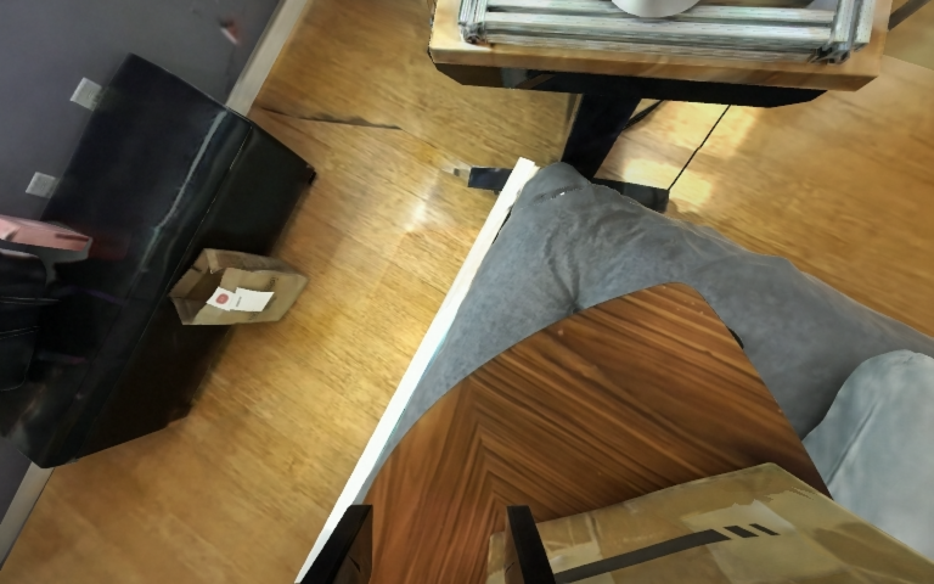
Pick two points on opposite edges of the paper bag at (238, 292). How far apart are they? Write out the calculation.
Actual span ≈ 25.2 cm
Opposite edges: (238, 252), (238, 323)
Apparent span = 323 − 252 = 71 px
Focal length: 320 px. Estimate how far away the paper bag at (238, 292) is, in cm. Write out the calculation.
Depth = focal length × actual span ÷ apparent span = 320 × 25.2 ÷ 71 = 113.6 cm
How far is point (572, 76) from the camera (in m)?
0.520
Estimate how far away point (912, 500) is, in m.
0.435
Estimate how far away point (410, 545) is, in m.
0.245
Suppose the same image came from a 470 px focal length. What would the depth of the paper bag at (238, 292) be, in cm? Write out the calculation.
Depth = focal length × actual span ÷ apparent span = 470 × 25.2 ÷ 71 = 166.8 cm
